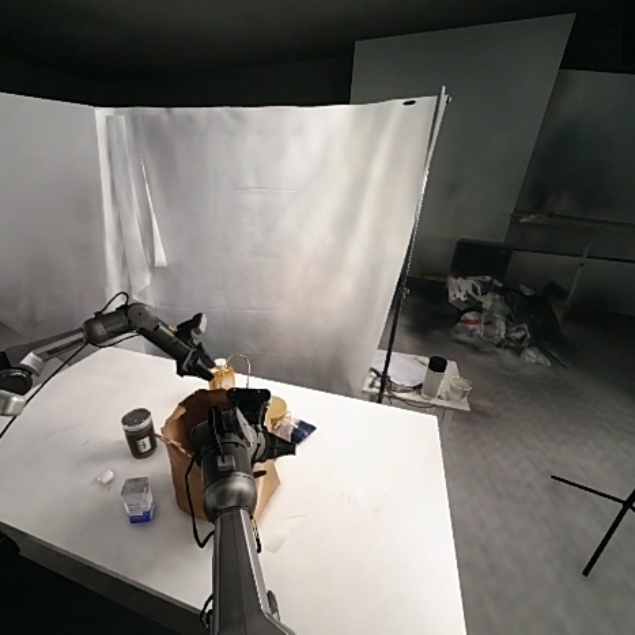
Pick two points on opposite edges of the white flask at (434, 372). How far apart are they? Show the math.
Real size ≈ 17.9 cm
Endpoints: (428, 396), (439, 357)
Size in the image = √((439 − 428)² + (396 − 357)²) = 41 px
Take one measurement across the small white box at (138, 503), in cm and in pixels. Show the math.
Real size ≈ 10.8 cm
Endpoints: (132, 478), (143, 522)
Size in the image = √((143 − 132)² + (522 − 478)²) = 45 px
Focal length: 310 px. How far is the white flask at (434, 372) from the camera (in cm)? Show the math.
Distance from the camera = focal length × real size / size in the image = 310 × 17.9 / 41 = 135.3 cm
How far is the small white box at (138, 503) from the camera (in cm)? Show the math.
Distance from the camera = focal length × real size / size in the image = 310 × 10.8 / 45 = 74.4 cm
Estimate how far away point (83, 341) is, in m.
0.650
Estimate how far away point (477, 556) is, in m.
1.359
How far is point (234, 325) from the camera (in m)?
1.559
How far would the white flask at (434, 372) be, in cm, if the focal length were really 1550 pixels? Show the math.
Distance from the camera = focal length × real size / size in the image = 1550 × 17.9 / 41 = 676.7 cm
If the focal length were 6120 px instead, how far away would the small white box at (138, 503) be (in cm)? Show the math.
Distance from the camera = focal length × real size / size in the image = 6120 × 10.8 / 45 = 1468.8 cm
